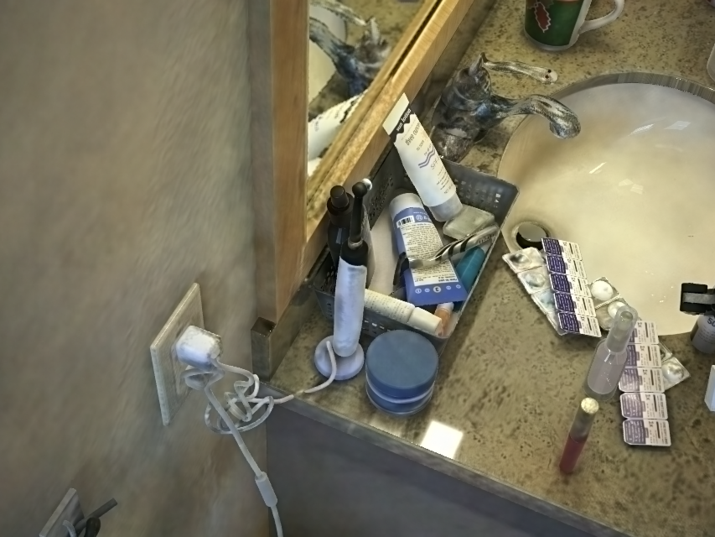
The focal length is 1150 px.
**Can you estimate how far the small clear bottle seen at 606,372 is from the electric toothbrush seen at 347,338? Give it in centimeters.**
25.7

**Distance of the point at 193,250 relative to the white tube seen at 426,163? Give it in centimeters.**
42.3

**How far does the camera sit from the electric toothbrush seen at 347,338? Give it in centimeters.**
114.1

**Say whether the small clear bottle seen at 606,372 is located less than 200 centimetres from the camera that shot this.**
yes

